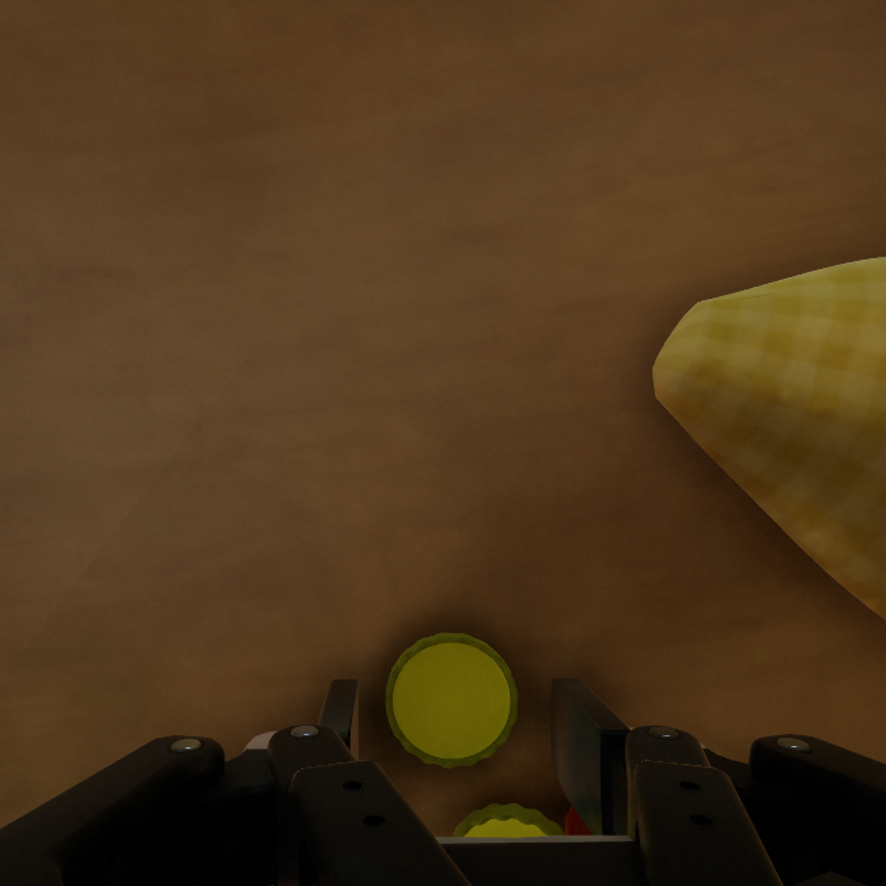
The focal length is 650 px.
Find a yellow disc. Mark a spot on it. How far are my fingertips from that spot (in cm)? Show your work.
Where the fingertips would meet: pixel (454, 719), depth: about 15.5 cm
Yellow disc: pixel (453, 692), depth: about 15.4 cm
Ahead = object depth - fingertip depth = 15.4 - 15.5 = -0.1 cm
Right of the fingertips: about 0.0 cm
Down from the fingertips: about -0.7 cm
Distance = sqrt(ahead^2 + right^2 + down^2) = sqrt((-0.1)^2 + 0.0^2 + (-0.7)^2) = 0.7 cm
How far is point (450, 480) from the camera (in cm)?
15.7
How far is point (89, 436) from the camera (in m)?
0.160
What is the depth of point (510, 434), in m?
0.156
